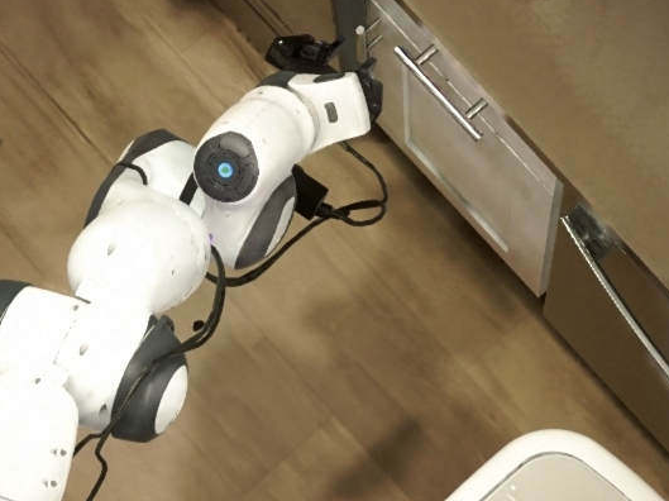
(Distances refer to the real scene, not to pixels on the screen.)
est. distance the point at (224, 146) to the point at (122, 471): 95cm
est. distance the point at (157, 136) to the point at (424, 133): 60cm
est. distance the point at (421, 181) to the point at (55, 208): 45cm
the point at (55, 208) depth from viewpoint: 478cm
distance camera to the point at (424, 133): 449cm
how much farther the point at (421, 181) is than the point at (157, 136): 82cm
